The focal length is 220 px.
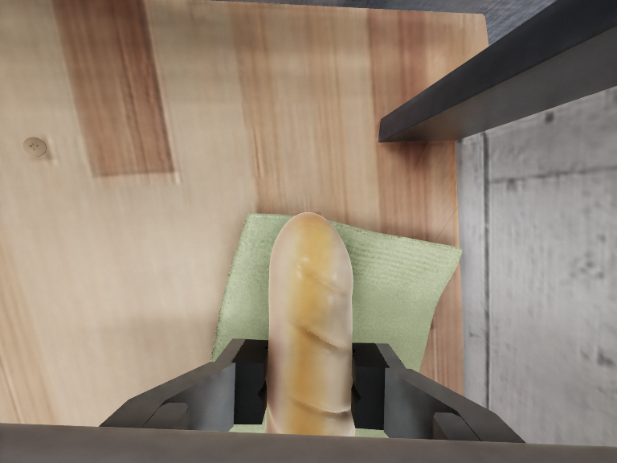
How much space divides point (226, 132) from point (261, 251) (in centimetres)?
5.3

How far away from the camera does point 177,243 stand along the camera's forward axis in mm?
94

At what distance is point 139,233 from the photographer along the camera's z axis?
91mm

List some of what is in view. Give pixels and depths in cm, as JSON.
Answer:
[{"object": "bread loaf", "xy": [312, 362], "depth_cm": 6.1}]

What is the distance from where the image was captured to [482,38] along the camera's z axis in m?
0.112

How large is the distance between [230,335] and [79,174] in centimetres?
8.8

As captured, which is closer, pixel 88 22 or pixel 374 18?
pixel 88 22

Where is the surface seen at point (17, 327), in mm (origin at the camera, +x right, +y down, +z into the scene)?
(-115, 38, 86)

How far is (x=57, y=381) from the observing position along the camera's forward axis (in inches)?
3.55

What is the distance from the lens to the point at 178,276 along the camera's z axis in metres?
0.095

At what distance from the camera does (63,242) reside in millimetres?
86

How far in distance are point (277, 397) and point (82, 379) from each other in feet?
0.305

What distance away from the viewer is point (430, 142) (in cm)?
11.2

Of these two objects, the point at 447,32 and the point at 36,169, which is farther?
the point at 447,32

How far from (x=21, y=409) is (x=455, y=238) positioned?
0.214 m

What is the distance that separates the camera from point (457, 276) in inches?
4.89

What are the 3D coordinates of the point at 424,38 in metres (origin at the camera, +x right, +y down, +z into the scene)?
(0.057, -0.095, 0.106)
